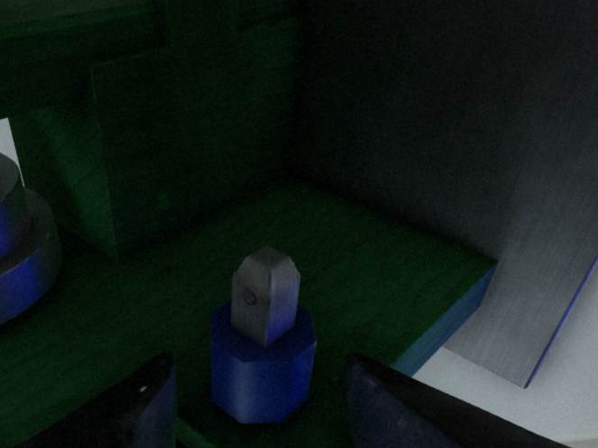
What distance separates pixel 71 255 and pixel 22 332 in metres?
0.035

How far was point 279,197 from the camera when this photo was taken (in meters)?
0.192

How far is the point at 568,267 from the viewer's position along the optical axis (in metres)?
0.158

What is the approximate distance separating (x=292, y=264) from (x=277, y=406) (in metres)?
0.029

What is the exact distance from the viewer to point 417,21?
6.33 inches

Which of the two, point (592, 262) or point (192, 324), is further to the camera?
point (592, 262)

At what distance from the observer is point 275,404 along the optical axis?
0.100m

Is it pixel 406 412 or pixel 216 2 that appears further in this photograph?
pixel 216 2

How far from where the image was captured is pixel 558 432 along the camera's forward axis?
0.188 m

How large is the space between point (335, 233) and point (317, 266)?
0.065 feet

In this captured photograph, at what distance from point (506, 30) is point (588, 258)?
6.2 centimetres

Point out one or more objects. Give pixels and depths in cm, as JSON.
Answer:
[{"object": "shaft", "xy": [268, 364], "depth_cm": 9.4}]

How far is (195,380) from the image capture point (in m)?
0.111

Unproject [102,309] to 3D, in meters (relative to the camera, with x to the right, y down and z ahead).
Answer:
(-0.051, 0.022, 0.131)

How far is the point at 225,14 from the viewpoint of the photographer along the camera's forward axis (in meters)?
0.153

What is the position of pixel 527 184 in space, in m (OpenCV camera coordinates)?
(0.059, -0.009, 0.157)

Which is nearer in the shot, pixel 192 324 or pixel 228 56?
pixel 192 324

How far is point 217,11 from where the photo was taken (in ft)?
0.492
